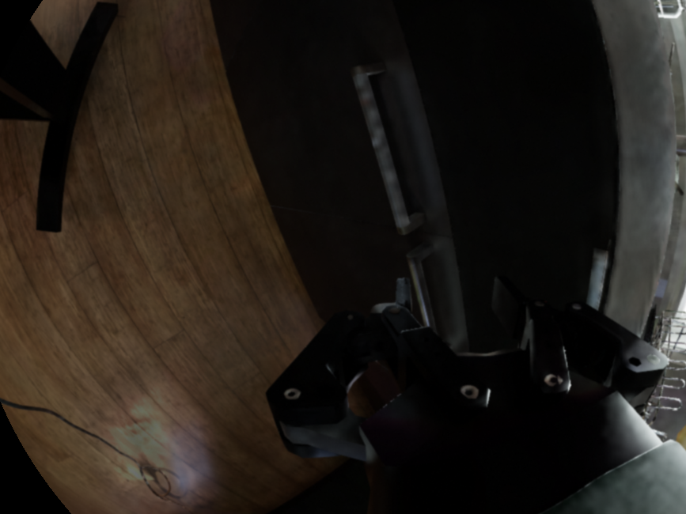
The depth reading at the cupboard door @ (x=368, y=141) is 31 centimeters.
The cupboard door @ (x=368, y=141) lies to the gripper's left.
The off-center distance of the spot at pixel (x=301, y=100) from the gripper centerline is 18 centimeters to the left.
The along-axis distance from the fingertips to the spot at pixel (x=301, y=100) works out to 26 centimeters.
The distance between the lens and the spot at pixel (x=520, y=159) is 19 centimeters.
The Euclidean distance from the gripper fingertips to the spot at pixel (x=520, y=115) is 13 centimeters.
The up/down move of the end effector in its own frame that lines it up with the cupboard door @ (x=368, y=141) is 10 centimeters up.
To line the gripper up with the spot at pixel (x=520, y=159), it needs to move 6 centimeters to the right.
